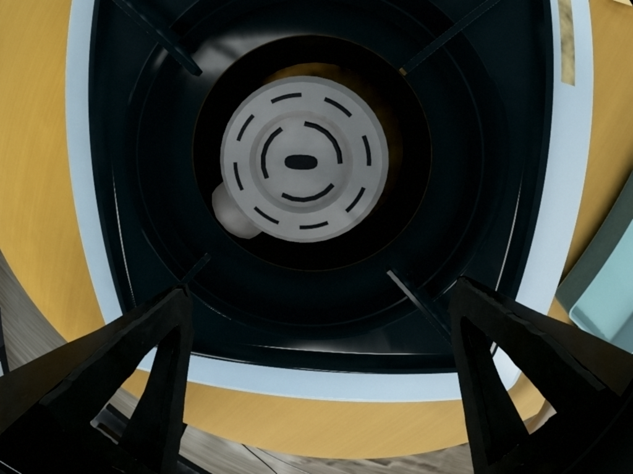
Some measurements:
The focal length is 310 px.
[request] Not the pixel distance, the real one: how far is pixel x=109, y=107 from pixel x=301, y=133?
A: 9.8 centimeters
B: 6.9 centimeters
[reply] A
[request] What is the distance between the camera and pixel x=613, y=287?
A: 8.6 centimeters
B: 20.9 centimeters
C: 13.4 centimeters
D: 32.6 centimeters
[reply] B
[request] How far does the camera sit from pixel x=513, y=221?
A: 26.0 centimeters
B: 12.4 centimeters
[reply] B
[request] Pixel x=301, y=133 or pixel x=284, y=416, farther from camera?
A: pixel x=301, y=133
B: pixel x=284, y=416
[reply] B
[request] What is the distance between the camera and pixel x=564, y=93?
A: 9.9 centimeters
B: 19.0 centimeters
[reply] A
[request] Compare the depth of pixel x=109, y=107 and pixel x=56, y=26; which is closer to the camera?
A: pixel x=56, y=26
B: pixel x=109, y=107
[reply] B
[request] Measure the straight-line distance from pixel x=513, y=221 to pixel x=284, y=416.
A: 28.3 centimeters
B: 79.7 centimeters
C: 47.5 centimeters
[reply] A
